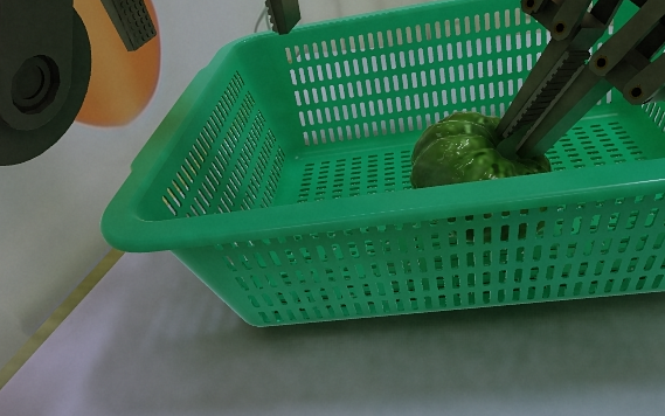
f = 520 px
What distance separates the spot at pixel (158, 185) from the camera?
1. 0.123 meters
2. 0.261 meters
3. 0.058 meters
2.
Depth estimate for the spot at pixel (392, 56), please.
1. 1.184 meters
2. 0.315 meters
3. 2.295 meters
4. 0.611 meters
4.
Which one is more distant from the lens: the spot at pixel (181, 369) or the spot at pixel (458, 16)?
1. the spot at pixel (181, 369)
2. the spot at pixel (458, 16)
2.
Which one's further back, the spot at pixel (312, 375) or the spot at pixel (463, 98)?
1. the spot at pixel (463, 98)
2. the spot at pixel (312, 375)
1.
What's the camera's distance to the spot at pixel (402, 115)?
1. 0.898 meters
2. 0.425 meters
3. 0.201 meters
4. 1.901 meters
2.
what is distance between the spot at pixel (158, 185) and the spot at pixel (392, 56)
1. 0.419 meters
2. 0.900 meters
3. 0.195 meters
1.
